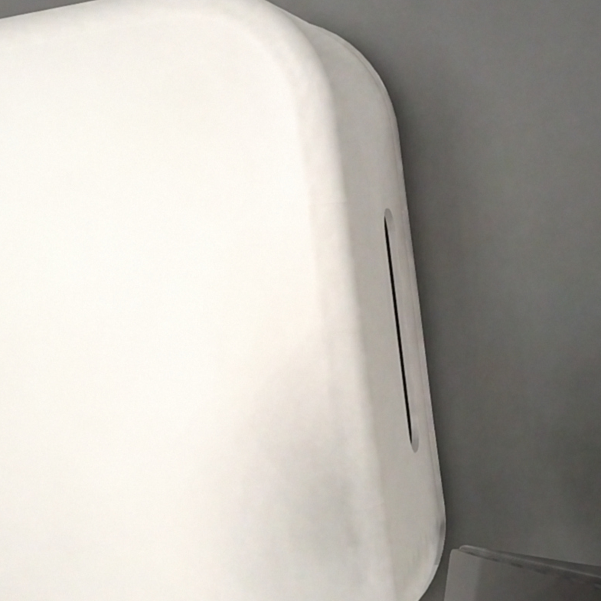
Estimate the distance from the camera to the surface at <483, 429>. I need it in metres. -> I'd estimate 0.300 metres.
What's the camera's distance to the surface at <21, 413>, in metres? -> It's roughly 0.228 metres from the lens.
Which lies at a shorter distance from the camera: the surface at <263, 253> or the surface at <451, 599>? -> The surface at <451, 599> is closer.
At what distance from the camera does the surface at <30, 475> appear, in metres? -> Somewhere near 0.229 metres.
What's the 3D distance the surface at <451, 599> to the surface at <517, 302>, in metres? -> About 0.179 metres apart.
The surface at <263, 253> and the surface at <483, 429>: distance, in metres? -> The distance is about 0.121 metres.
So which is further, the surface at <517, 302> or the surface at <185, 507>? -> The farther one is the surface at <517, 302>.
